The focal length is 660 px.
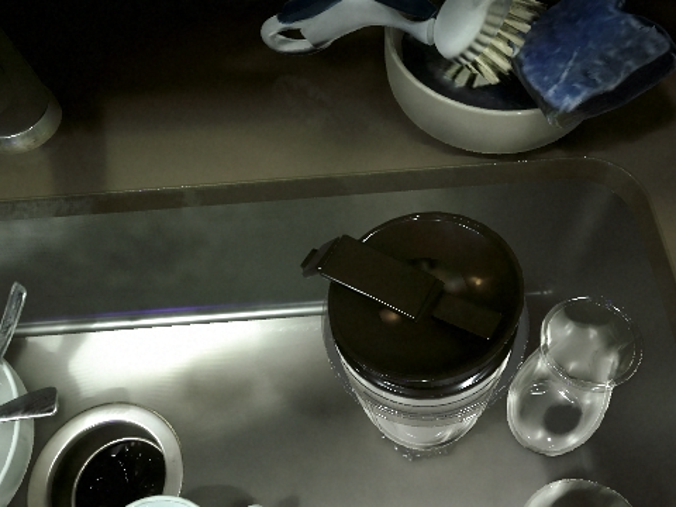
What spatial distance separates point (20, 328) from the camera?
539 mm

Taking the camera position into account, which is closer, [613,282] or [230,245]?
[613,282]

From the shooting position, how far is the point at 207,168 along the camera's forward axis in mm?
384

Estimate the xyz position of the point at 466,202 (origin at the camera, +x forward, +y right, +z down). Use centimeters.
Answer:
(43.4, 8.5, -3.4)

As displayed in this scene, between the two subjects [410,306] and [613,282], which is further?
[613,282]

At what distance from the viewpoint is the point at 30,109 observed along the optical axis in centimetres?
38.3

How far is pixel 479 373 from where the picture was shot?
1.007 feet

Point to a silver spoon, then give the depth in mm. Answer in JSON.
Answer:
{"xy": [3, 337], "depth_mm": 459}

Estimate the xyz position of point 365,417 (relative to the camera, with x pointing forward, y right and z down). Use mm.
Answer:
(499, 21, 124)

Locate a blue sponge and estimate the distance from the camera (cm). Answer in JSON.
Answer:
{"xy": [558, 64], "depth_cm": 32.7}

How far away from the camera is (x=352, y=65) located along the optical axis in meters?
0.417

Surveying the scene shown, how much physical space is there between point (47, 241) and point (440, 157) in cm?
26.8

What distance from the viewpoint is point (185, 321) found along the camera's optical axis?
1.754 ft

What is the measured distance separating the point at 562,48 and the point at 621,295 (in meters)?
0.165

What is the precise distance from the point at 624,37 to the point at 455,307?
0.153m

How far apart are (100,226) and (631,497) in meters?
0.381

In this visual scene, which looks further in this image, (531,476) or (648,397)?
(531,476)

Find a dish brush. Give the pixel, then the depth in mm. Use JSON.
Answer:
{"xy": [324, 24], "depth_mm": 367}

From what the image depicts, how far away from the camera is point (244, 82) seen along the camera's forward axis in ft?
1.362

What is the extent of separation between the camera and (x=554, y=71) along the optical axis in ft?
1.074

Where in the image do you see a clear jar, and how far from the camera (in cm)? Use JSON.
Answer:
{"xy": [396, 418], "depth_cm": 33.2}

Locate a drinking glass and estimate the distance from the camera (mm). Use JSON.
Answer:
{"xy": [547, 418], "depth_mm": 397}
